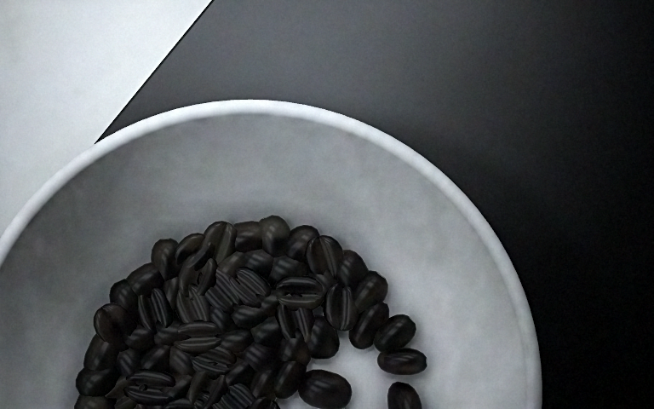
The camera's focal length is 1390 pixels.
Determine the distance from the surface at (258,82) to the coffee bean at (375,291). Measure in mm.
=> 59
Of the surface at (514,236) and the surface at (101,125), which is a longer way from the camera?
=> surface at (101,125)
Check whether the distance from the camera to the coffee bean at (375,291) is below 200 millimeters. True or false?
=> false
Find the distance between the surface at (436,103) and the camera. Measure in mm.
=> 337
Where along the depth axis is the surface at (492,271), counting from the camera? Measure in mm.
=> 286
